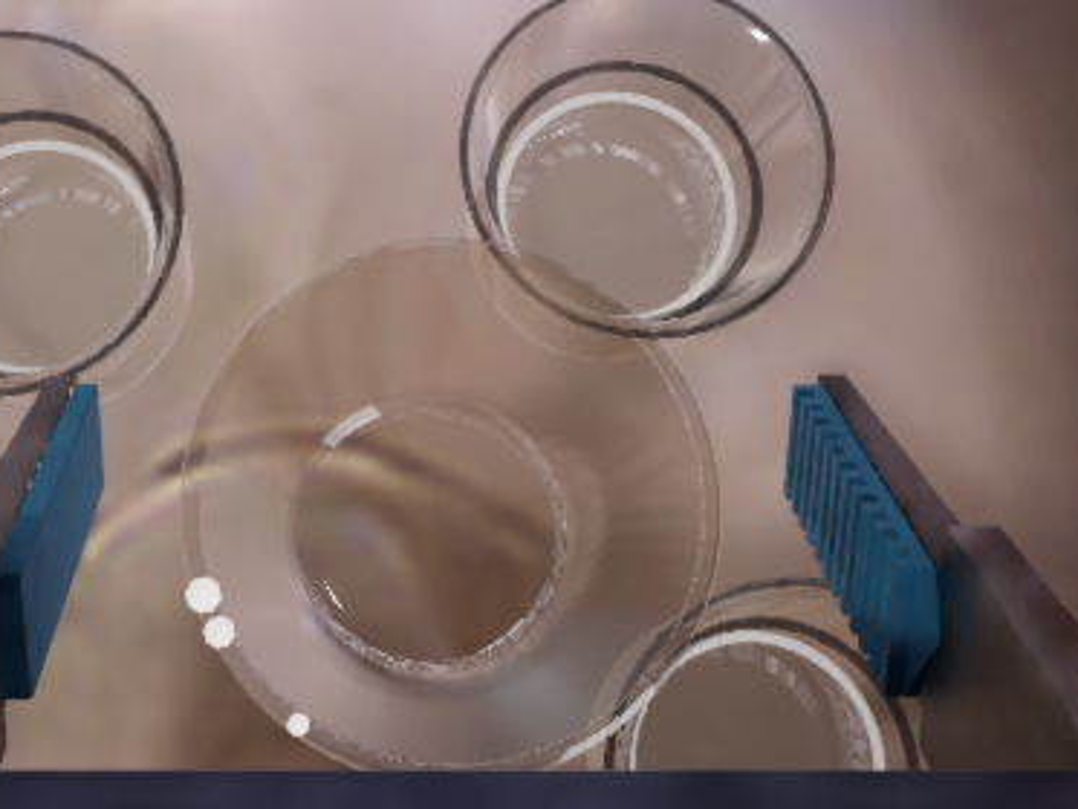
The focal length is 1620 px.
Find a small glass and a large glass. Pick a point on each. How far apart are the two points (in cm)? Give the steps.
Small glass: pixel (36, 218), depth ~ 29.8 cm
Large glass: pixel (475, 501), depth ~ 28.7 cm
Difference across the image ~ 9.5 cm
Depth difference = 29.8 - 28.7 = 1.1 cm
Total distance = sqrt(difference across the image**2 + depth difference**2) = sqrt(9.5**2 + 1.1**2) = 9.6 cm
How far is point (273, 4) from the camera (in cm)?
31.7
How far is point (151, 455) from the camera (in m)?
0.297
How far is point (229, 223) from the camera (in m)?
0.308
